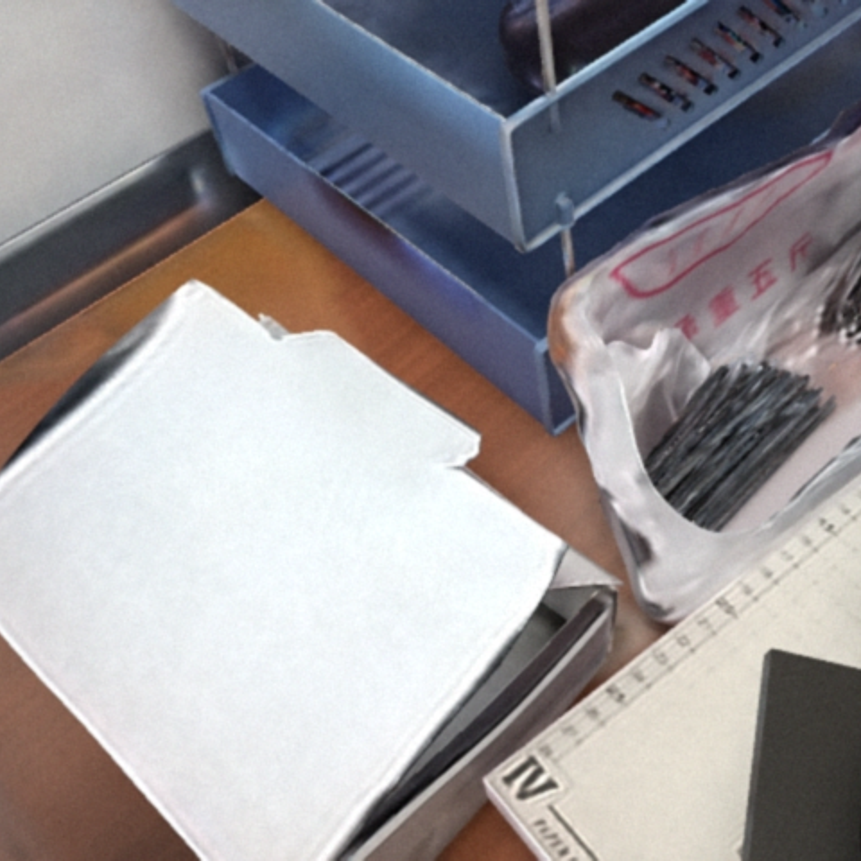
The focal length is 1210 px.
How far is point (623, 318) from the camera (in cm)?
49.2
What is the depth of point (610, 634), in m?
0.447
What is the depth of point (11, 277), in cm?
61.2
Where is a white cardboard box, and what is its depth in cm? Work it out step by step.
Location: (366, 616)
Opposite edges: (111, 756), (464, 420)
Apparent size = √((464 − 111)² + (756 − 420)²) = 487 px
True size ≈ 16.0 cm
Distance = focal length × true size ÷ apparent size = 1210 × 16.0 ÷ 487 = 39.8 cm
